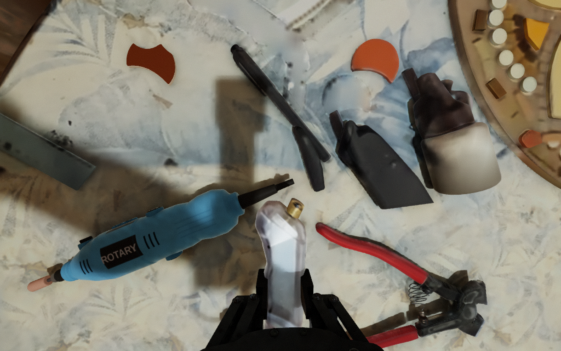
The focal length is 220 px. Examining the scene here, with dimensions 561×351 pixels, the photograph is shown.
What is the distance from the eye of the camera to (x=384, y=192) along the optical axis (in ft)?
0.713

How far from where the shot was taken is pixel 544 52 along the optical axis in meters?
0.226

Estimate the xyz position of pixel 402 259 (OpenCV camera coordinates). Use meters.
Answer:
(0.128, 0.088, 0.227)

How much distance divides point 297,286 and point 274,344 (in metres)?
0.055

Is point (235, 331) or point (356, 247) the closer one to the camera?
point (235, 331)

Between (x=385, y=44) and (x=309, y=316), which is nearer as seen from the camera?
(x=309, y=316)

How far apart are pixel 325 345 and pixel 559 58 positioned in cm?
35.6

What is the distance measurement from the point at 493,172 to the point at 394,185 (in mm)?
79

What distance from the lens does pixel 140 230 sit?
0.189 meters

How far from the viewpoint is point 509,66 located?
225 mm

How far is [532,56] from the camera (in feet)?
0.741

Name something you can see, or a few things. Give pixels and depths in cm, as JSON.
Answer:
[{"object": "red handled tile nippers", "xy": [471, 320], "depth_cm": 22.4}, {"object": "ruler", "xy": [70, 168], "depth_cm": 21.8}]

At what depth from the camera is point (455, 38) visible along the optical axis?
0.227m

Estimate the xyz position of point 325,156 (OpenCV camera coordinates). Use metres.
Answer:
(0.046, -0.019, 0.221)

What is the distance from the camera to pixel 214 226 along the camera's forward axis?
0.189 m

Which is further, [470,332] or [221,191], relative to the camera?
[470,332]

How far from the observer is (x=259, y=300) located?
137 mm

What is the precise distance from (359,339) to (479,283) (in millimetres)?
204
